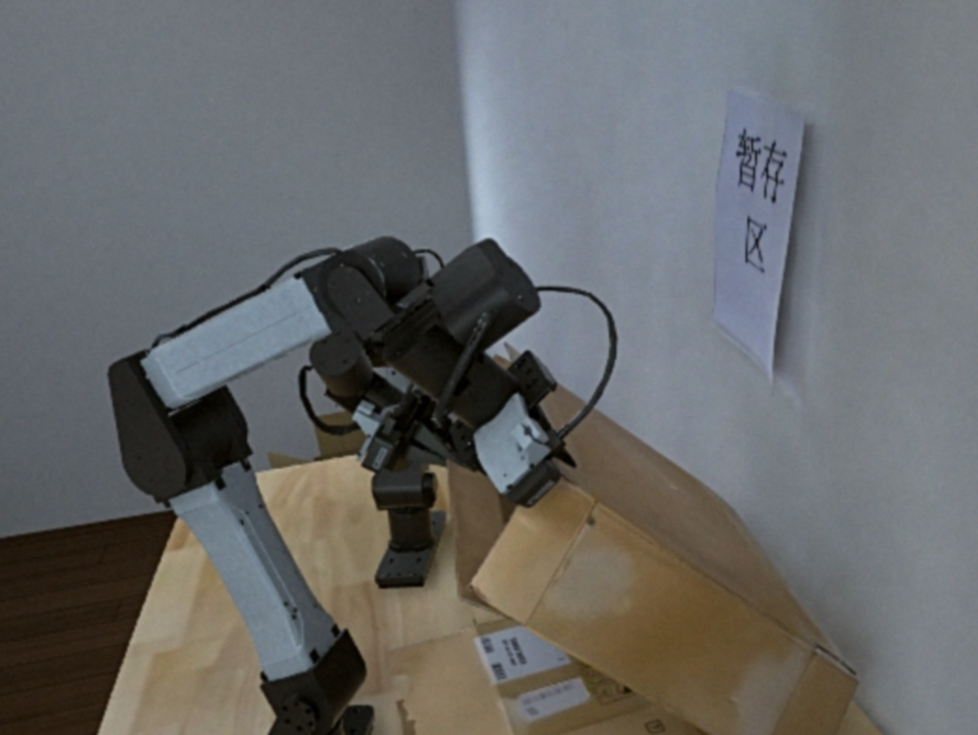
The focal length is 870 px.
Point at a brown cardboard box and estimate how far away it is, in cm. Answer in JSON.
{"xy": [739, 634], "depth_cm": 81.0}
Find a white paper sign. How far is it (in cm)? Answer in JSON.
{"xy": [769, 132], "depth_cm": 96.8}
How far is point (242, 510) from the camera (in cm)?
78.1
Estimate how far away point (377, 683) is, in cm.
102.6
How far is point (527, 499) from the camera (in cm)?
67.8
